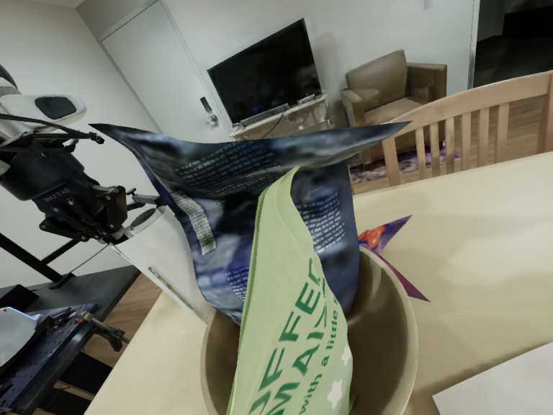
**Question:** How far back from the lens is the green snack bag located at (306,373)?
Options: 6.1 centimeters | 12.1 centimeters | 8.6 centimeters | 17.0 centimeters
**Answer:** 17.0 centimeters

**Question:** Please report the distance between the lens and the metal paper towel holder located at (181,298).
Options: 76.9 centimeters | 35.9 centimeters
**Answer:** 35.9 centimeters

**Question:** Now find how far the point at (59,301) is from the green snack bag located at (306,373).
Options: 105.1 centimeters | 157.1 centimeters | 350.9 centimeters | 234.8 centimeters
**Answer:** 105.1 centimeters

